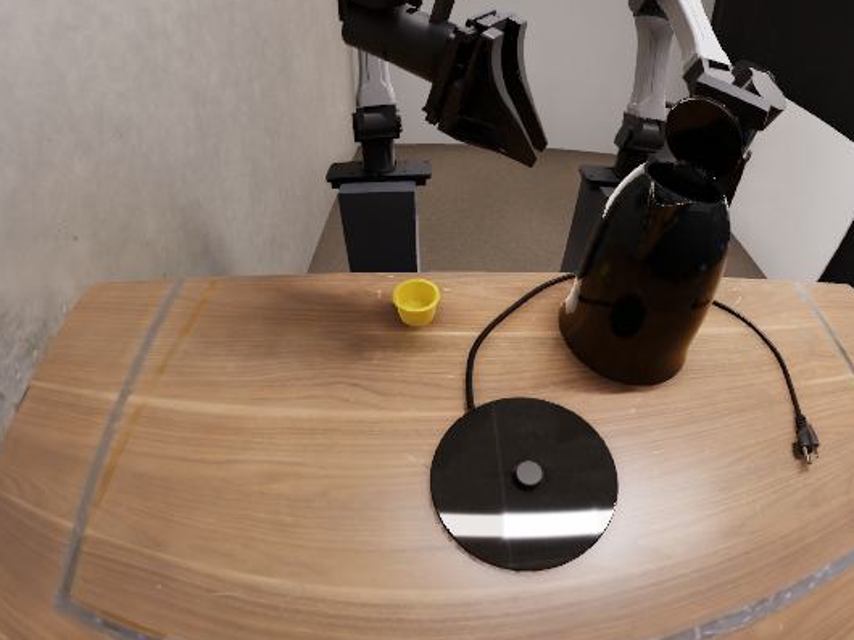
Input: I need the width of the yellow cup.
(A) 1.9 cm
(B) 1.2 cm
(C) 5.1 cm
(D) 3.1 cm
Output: C
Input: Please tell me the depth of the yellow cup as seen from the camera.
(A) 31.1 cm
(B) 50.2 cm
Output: B
